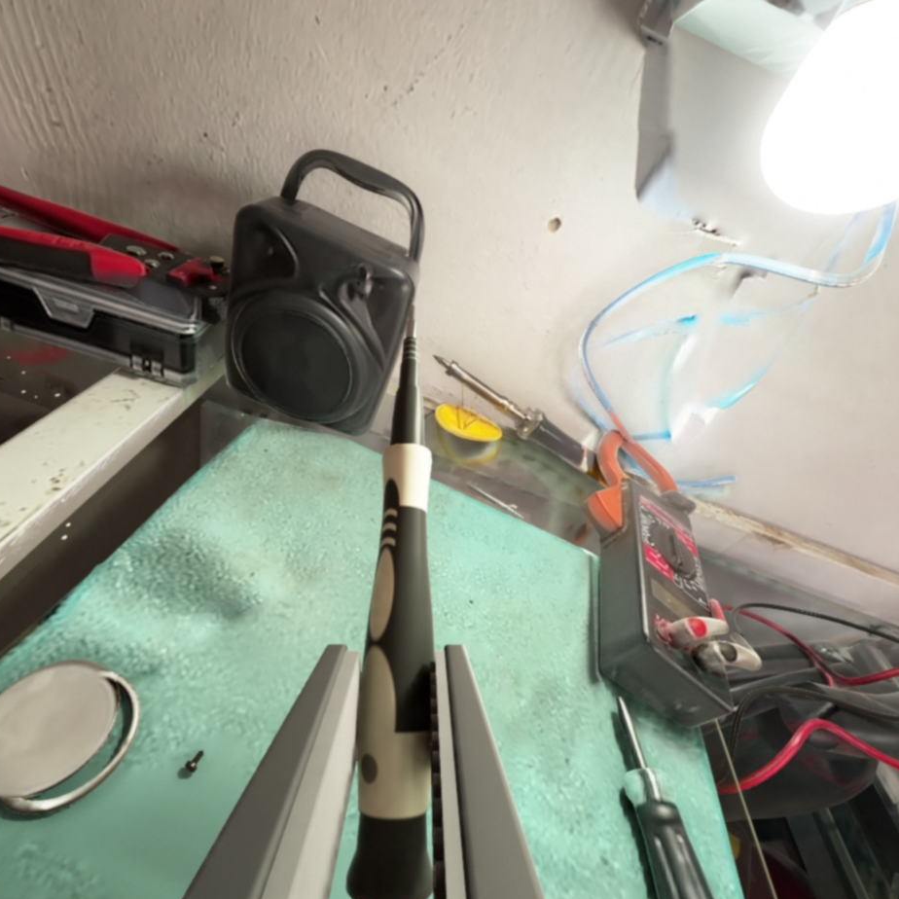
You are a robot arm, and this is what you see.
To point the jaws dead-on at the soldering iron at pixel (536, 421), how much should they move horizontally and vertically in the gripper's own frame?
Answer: right by 0.097 metres, up by 0.060 metres
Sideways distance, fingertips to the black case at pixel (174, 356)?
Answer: left by 0.157 metres
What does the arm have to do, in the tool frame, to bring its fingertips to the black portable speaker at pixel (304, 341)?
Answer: left by 0.065 metres, up by 0.108 metres, forward by 0.161 metres
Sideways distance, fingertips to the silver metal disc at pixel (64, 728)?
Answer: left by 0.115 metres
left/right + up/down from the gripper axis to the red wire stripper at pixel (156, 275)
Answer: left by 0.157 metres, up by 0.149 metres
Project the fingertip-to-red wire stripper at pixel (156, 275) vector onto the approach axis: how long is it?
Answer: 0.168 metres
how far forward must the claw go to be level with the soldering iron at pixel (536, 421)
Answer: 0.250 metres
